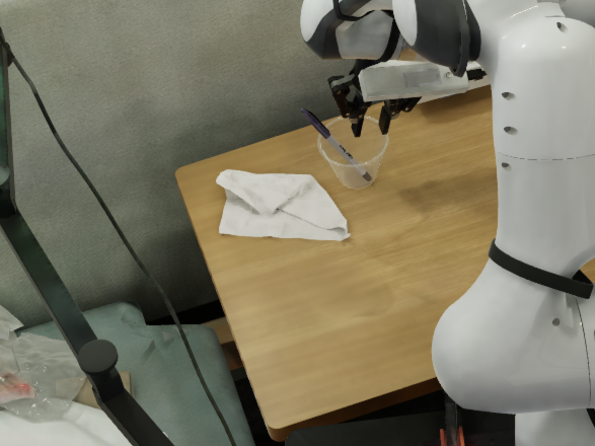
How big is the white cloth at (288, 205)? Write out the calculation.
Actual size ≈ 16.3 cm
Edge pixels: (226, 202), (338, 209)
Apparent size = √((338 − 226)² + (209 − 202)²) = 112 px
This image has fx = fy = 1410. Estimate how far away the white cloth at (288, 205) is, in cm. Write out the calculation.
Depth = focal length × actual size / apparent size = 1410 × 16.3 / 112 = 205.2 cm
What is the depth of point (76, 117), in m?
2.127
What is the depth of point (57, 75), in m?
2.069
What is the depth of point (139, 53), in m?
2.076
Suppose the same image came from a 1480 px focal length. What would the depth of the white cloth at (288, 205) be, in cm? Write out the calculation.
Depth = focal length × actual size / apparent size = 1480 × 16.3 / 112 = 215.4 cm
